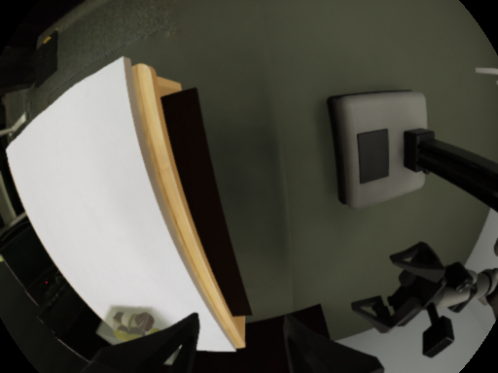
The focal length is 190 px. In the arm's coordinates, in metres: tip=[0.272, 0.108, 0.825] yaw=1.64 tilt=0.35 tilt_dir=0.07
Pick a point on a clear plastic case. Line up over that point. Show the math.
Clear plastic case: pixel (133, 322)
Spot straight below the gripper: (247, 138)
Gap right in the image ≈ -0.272 m
Gap up in the image ≈ -0.308 m
Image right, in the arm's axes = (cos(yaw), sin(yaw)) = (cos(1.64), sin(1.64)) = (-0.069, 0.998)
Image up, in the arm's axes = (-sin(yaw), cos(yaw)) = (-0.998, -0.069)
Move = gap right × image right + gap up × image up = -0.272 × (-0.069, 0.998) + (-0.308) × (-0.998, -0.069) = (0.326, -0.250) m
Goal = tip + move = (0.272, 0.108) + (0.326, -0.250) = (0.598, -0.142) m
Length of the move = √(0.326² + (-0.250)²) = 0.411 m
Lined up to begin with (within 0.02 m)? 0.411 ≥ 0.02, so no
